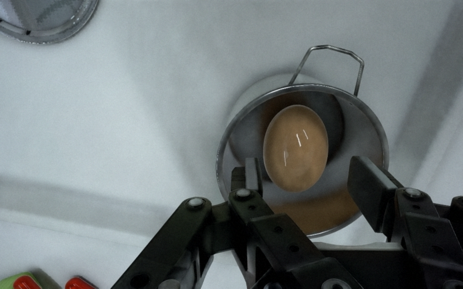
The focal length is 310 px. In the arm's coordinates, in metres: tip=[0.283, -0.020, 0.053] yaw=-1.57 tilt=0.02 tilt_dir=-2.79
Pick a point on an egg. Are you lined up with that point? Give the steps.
Egg: pixel (283, 144)
Where the gripper would land: (293, 152)
Offset right in the image ≈ -0.006 m
Offset up in the image ≈ 0.004 m
Image right, in the arm's axes = (cos(yaw), sin(yaw)) = (cos(-1.57), sin(-1.57)) = (0.001, -1.000)
Image up, in the arm's axes = (-sin(yaw), cos(yaw)) = (1.000, 0.001)
Move = offset right × image right + offset up × image up = -0.006 × (0.001, -1.000) + 0.004 × (1.000, 0.001) = (0.004, 0.006) m
Goal = tip + move = (0.283, -0.020) + (0.004, 0.006) = (0.287, -0.014) m
Distance to move = √(0.004² + 0.006²) = 0.007 m
Lined up (within 0.02 m)? 0.007 < 0.02, so yes
